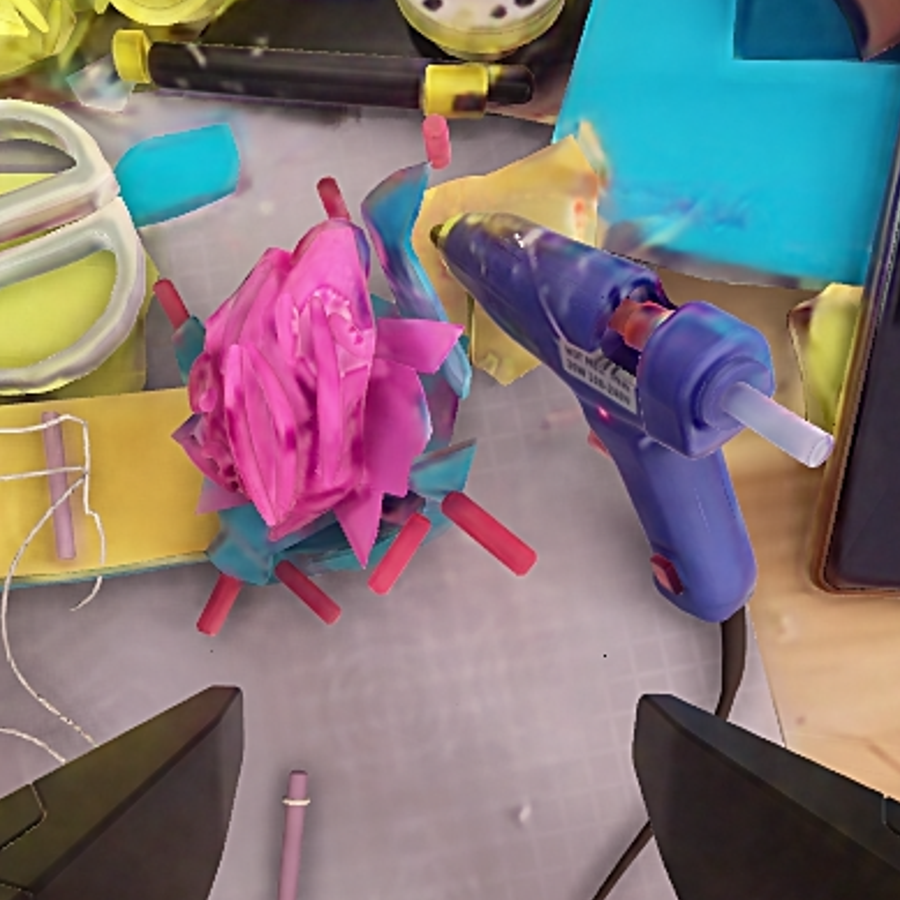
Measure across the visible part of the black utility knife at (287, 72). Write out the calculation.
Physical size ≈ 13.5 cm
Edges: (113, 57), (531, 95)
Size in the image = sqrt((531 - 113)^2 + (95 - 57)^2) = 420 px
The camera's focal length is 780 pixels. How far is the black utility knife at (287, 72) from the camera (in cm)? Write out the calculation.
Distance = focal length * physical size / size in the image = 780 * 13.5 / 420 = 25.1 cm
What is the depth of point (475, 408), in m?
0.25
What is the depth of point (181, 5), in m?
0.24
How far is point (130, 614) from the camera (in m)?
0.24
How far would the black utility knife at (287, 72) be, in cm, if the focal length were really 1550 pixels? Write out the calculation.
Distance = focal length * physical size / size in the image = 1550 * 13.5 / 420 = 49.8 cm
